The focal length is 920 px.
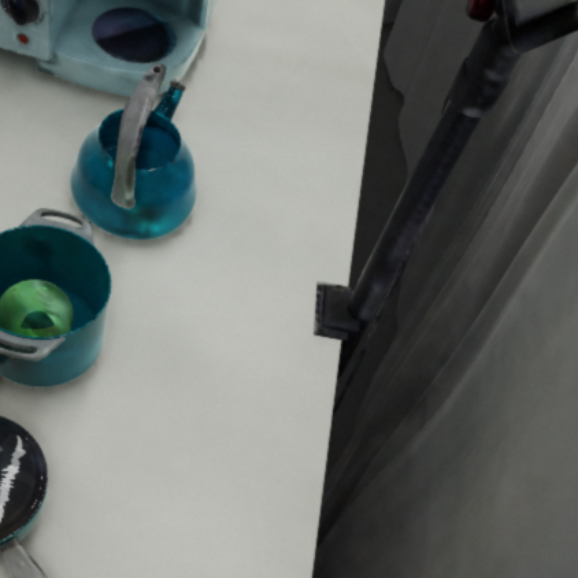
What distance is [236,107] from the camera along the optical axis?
40.32 inches

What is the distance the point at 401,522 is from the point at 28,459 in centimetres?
36.2

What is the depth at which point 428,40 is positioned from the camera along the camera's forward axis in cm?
217.4

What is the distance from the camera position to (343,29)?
44.91 inches

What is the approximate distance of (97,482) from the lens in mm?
731

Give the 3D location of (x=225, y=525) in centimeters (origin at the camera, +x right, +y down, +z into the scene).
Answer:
(-5.2, 19.4, 73.2)

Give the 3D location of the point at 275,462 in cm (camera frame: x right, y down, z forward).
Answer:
(-1.1, 15.0, 77.7)

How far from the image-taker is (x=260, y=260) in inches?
35.65

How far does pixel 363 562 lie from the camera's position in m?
0.93

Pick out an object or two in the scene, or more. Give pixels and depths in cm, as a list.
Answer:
- teal kettle [144, 152]: 95.3 cm
- teal pot [44, 241]: 78.4 cm

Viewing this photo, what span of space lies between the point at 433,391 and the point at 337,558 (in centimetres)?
23.6

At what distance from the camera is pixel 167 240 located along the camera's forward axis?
89.6 cm

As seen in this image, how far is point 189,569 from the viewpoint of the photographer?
2.307ft
